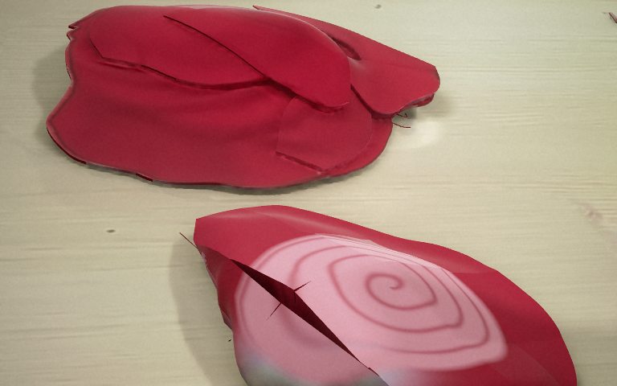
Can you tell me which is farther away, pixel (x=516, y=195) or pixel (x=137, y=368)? Pixel (x=516, y=195)
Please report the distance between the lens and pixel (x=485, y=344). 53.8 cm
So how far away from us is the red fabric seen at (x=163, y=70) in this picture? 68.4 cm
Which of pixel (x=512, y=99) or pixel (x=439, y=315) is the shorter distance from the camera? Pixel (x=439, y=315)
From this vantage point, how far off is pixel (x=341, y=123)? 68.4 cm
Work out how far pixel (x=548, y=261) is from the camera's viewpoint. 63.1 cm
